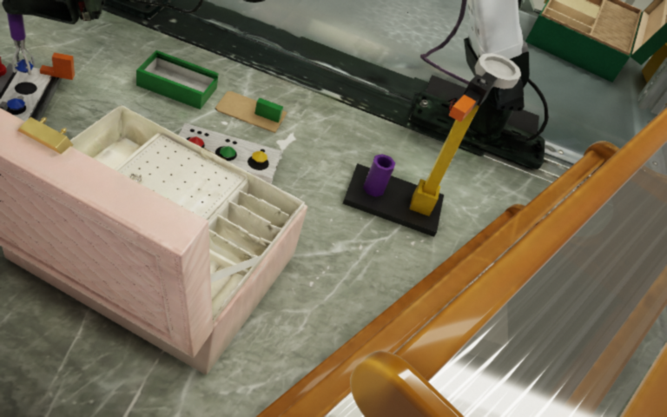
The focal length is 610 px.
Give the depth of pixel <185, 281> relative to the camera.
Approximately 37.2cm.
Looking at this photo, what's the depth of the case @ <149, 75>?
Approximately 78.2cm.
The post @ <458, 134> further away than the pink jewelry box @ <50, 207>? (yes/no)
Yes.
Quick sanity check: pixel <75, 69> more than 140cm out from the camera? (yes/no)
No.
